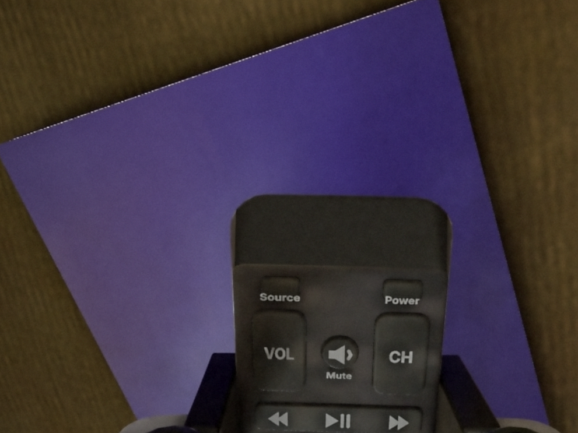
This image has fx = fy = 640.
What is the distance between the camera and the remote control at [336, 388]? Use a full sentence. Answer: In camera coordinates, the remote control at [336, 388] has a depth of 135 mm.
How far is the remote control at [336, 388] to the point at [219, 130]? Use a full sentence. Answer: The direct distance between the remote control at [336, 388] and the point at [219, 130] works out to 103 mm.
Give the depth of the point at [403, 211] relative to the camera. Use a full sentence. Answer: The camera sees the point at [403, 211] at a depth of 131 mm.
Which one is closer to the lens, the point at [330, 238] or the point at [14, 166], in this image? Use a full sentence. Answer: In the comparison between the point at [330, 238] and the point at [14, 166], the closer to the camera is the point at [330, 238].
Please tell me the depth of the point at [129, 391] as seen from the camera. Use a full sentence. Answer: Relative to the camera, the point at [129, 391] sits at a depth of 255 mm.
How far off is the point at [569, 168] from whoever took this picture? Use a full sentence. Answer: The image puts the point at [569, 168] at a depth of 204 mm.
